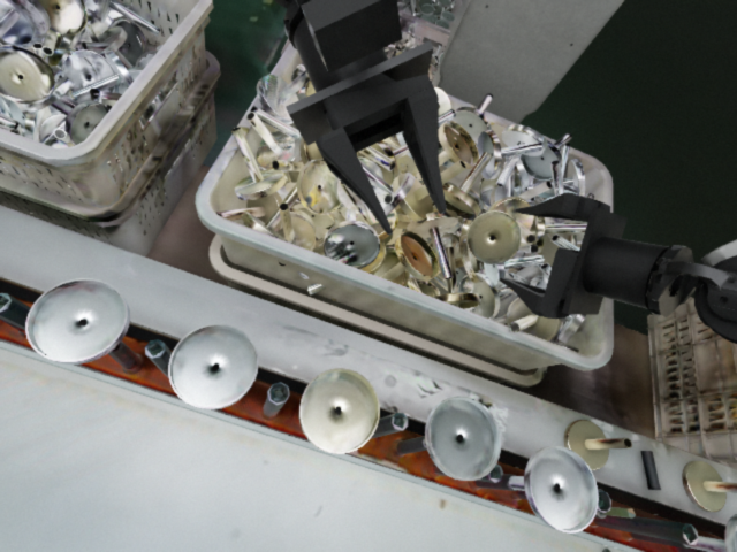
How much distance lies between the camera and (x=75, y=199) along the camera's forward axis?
1.755ft

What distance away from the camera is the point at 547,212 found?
0.412 m

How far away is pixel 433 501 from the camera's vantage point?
19.30 inches

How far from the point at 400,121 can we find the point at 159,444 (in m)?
0.419

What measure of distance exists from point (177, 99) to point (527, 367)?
657 mm

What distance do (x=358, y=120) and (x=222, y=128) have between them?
1556mm

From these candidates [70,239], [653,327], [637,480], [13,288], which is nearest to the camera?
[13,288]

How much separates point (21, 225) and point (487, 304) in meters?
0.591

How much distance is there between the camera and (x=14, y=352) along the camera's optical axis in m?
0.437

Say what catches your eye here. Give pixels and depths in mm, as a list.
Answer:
- white plastic bin [219, 185]: 470 mm
- crate [116, 216]: 543 mm

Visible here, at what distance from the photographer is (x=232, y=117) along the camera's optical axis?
1.654 meters

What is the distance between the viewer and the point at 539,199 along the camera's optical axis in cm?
68.2

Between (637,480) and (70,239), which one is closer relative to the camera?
(70,239)

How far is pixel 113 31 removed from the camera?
1.982ft

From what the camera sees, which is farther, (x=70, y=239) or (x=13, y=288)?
(x=70, y=239)

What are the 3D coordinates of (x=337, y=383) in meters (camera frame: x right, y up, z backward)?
(-0.025, -0.090, -0.338)

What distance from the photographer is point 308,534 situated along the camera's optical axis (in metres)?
0.447

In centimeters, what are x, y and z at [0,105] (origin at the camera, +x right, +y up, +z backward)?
(-45.8, 21.3, -50.6)
